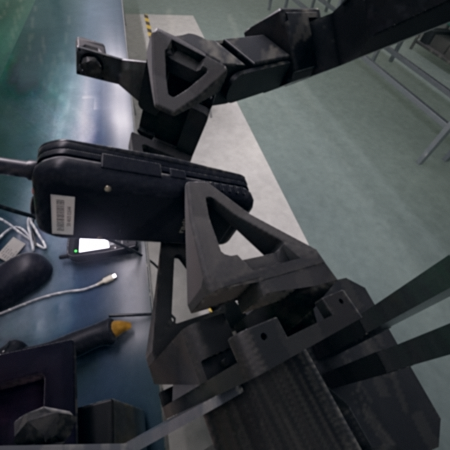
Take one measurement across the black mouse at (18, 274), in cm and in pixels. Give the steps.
Physical span ~ 6.8 cm
Edge pixels: (9, 259), (29, 293)
Span in pixels = sqrt((29 - 9)**2 + (293 - 259)**2) = 39 px
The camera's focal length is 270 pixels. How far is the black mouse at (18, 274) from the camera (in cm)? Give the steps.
Distance = focal length * physical span / span in pixels = 270 * 6.8 / 39 = 47.1 cm
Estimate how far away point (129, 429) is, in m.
0.28
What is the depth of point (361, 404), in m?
0.92
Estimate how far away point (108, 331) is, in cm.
41.3
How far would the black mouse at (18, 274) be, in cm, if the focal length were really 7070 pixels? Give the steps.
Distance = focal length * physical span / span in pixels = 7070 * 6.8 / 39 = 1232.7 cm
